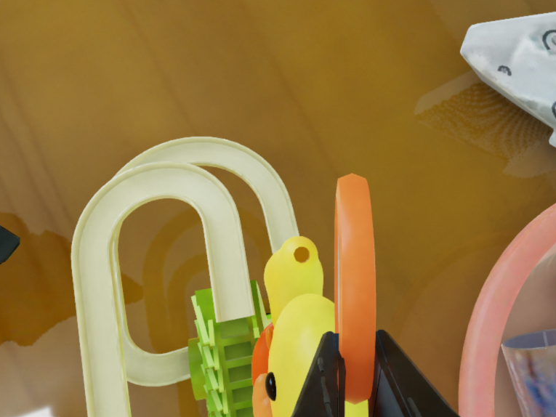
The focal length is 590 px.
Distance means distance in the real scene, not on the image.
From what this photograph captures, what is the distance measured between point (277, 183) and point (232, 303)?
9.7cm

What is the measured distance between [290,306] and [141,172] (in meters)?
0.10

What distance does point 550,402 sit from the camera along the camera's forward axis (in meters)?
0.34

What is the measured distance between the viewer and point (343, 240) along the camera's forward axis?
95 millimetres

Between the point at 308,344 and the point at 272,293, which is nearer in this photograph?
the point at 308,344

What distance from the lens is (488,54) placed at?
37.1 centimetres

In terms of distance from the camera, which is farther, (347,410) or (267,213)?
(267,213)

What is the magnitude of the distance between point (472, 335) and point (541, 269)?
110 millimetres

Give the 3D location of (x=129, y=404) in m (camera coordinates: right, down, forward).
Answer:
(-0.060, 0.079, 0.250)

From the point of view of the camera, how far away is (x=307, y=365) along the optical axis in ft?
0.58

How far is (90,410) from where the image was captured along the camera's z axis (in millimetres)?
246

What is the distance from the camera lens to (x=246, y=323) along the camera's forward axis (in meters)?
0.24

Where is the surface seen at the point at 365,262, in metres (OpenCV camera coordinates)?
(0.014, 0.009, 0.093)

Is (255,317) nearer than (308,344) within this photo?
No

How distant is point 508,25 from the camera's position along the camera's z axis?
37.4cm

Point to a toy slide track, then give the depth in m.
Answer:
(274, 356), 0.194 m

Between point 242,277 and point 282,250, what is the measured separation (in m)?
0.04

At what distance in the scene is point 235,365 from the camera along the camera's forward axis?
25.3 centimetres
